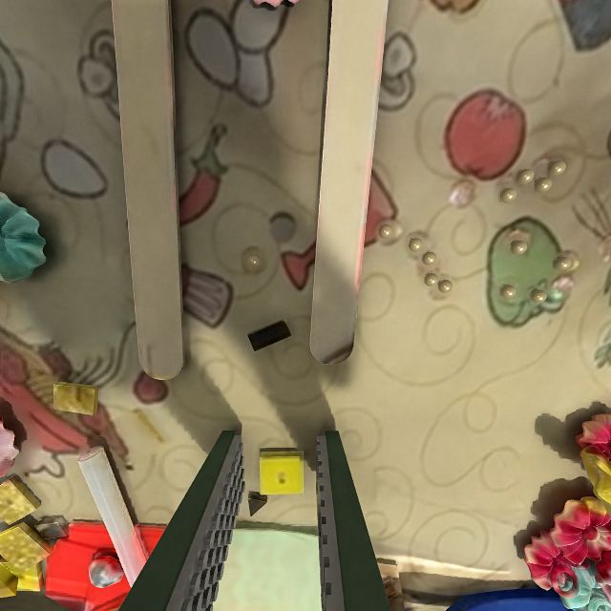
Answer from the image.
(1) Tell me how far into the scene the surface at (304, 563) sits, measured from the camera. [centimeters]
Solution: Around 10.0 centimeters.
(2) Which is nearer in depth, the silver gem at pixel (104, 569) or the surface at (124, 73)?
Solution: The surface at (124, 73), by the look of it.
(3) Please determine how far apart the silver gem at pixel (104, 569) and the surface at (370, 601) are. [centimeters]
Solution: Around 11.2 centimeters.
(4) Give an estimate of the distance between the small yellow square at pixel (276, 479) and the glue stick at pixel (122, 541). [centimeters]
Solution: It's about 6.0 centimeters.
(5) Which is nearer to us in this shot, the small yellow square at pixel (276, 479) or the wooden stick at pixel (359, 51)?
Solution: That's the wooden stick.
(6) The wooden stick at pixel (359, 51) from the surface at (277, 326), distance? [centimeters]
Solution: My estimate is 8.0 centimeters.
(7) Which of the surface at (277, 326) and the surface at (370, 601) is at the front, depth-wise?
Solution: That's the surface at (370, 601).
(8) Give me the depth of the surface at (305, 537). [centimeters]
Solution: 9.9 centimeters.
